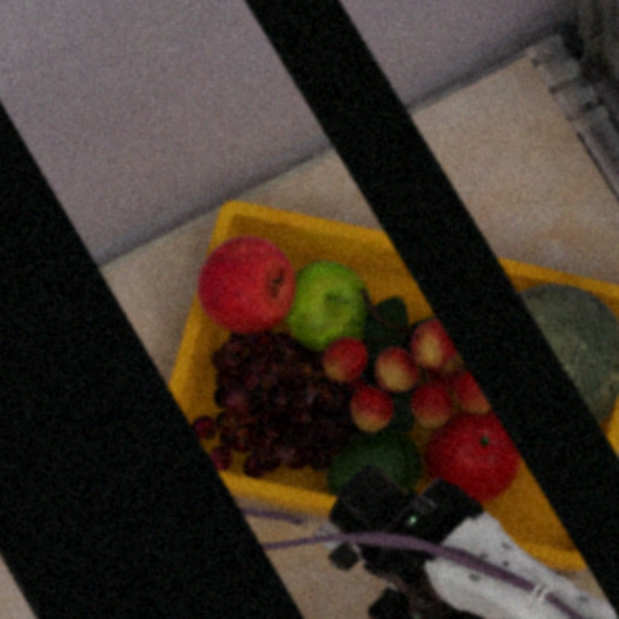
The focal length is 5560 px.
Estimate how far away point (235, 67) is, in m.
4.539
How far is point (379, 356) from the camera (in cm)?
458.9
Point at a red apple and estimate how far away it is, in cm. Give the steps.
Pixel: (252, 279)
Edges: (246, 234), (246, 333)
Apparent span = 333 - 234 = 99 px
Actual span ~ 8.2 cm
Depth = focal length * actual span / apparent span = 5560 * 8.2 / 99 = 460.5 cm
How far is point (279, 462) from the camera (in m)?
4.611
